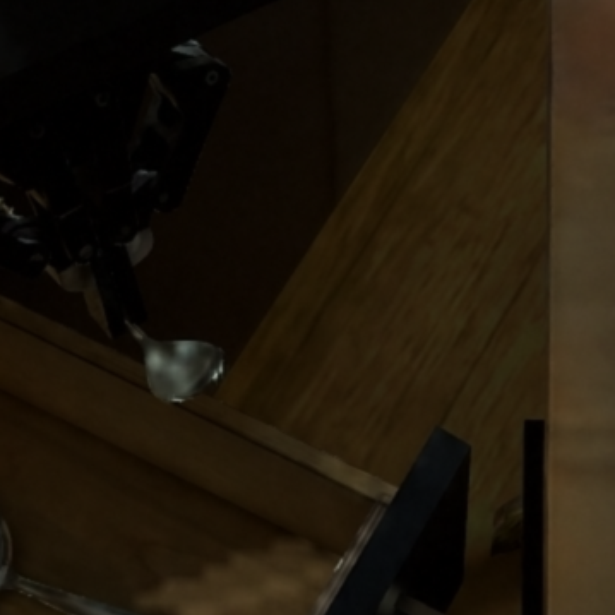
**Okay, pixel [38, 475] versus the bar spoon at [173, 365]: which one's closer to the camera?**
The bar spoon at [173, 365]

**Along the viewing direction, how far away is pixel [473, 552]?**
181.4 centimeters

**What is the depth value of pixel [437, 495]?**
105.4 centimeters

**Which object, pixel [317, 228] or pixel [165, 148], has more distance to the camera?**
Pixel [317, 228]

